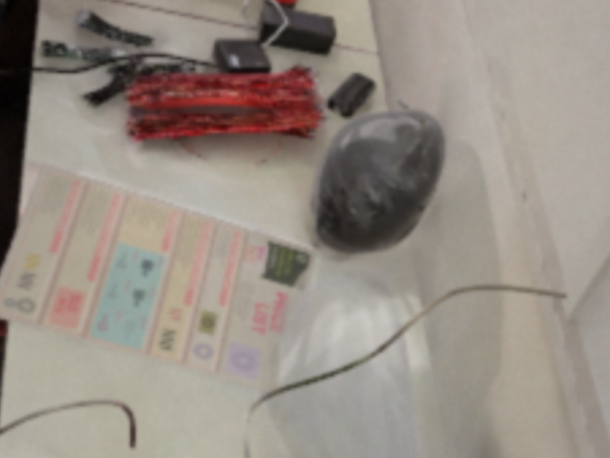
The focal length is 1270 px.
Which one's further back, pixel x=191, y=310 or pixel x=261, y=17?
a) pixel x=191, y=310
b) pixel x=261, y=17
-> b
Where along the depth axis is the flyer seen at x=199, y=288, counting from the camera?
a) 1.8 meters
b) 5.0 meters
c) 3.0 meters
d) 1.1 meters
-> a
Please estimate how far the flyer seen at x=199, y=288 lies from pixel x=261, y=17.
a) 0.6 meters
b) 0.4 meters
-> a
What's the straight distance from pixel x=367, y=28 over to pixel x=226, y=258?
a) 1.4 meters
b) 0.7 meters
c) 0.5 meters
d) 1.0 meters
-> b
For pixel x=226, y=258 and pixel x=28, y=25, which is farther from the camera?
a) pixel x=226, y=258
b) pixel x=28, y=25
-> b
Work out how far pixel x=14, y=128 is from pixel x=191, y=310.
a) 2.9 meters
b) 1.4 meters
c) 0.6 meters
-> b
Is the gap between the camera and pixel x=33, y=280 smaller than 3 meters?
a) No
b) Yes
-> b
Please report how much more distance separates the camera from pixel x=14, y=128 than from pixel x=367, y=28.
a) 1.0 meters
b) 0.6 meters
-> b
